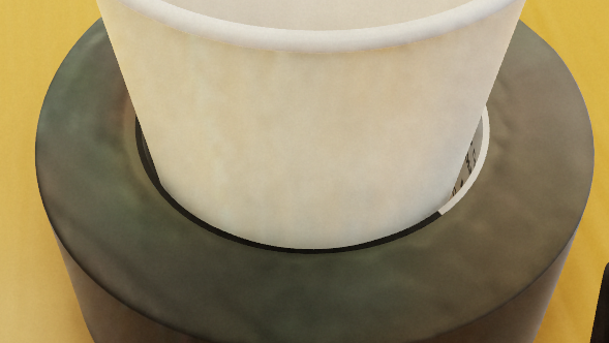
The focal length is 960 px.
Q: Find the distance between the black tape roll at (358, 309) and the camera. I need it in centimeters. Number only.
A: 18.0
Q: Find the distance between pixel (309, 321) and the camera. I need it in centimeters. Number only.
A: 17.8
Q: Find the distance between pixel (26, 201) and the camera. I need it in centimeters. Number only.
A: 25.5
Q: Find the distance between pixel (513, 151) and the camera. I need it in centimeters. Number only.
A: 20.7
Q: Find the distance between pixel (423, 322) and the camera. I need it in centimeters. Number only.
A: 17.8
